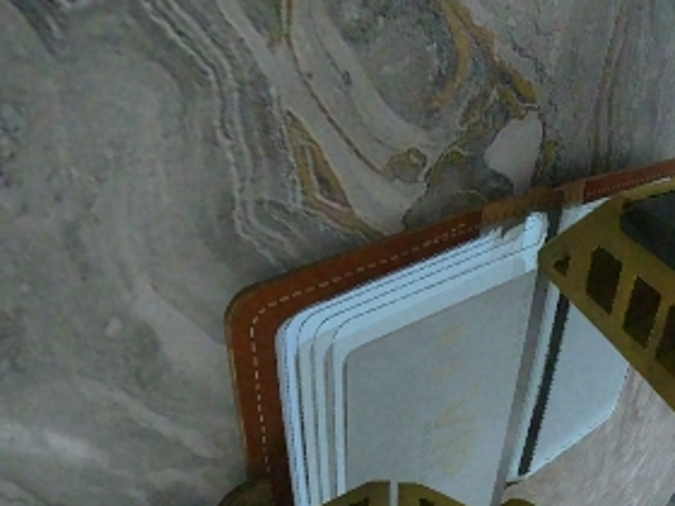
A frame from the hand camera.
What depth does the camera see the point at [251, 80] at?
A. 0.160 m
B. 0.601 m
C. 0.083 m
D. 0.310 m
C

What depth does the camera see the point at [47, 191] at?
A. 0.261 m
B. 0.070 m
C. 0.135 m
B

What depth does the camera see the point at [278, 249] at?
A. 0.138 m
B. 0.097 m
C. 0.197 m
B

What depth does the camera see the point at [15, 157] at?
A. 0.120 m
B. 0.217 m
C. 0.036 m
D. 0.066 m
D

